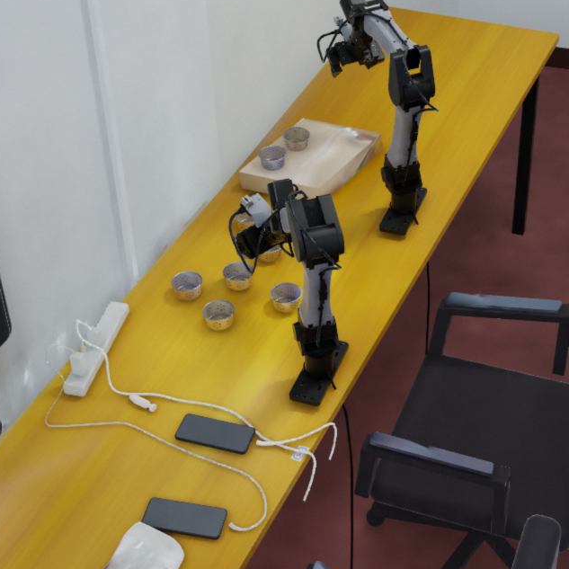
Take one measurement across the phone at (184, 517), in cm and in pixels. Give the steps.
Real span ≈ 15.8 cm
Opposite edges: (144, 511), (223, 524)
Span in pixels = sqrt((223 - 144)^2 + (524 - 511)^2) = 80 px
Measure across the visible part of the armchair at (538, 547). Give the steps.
Real span ≈ 6.7 cm
Opposite edges: (518, 544), (558, 550)
Span in pixels = sqrt((558 - 518)^2 + (550 - 544)^2) = 40 px
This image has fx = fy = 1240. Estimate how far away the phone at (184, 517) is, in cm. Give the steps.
Depth = focal length * real span / span in pixels = 1240 * 15.8 / 80 = 244.9 cm
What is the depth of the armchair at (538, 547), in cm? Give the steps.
Depth = focal length * real span / span in pixels = 1240 * 6.7 / 40 = 207.7 cm
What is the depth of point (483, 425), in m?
2.947
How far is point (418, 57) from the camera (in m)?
2.865
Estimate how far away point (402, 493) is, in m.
2.809
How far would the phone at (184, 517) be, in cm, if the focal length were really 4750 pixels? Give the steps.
Depth = focal length * real span / span in pixels = 4750 * 15.8 / 80 = 938.1 cm
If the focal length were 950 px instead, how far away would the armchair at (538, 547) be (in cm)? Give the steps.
Depth = focal length * real span / span in pixels = 950 * 6.7 / 40 = 159.1 cm
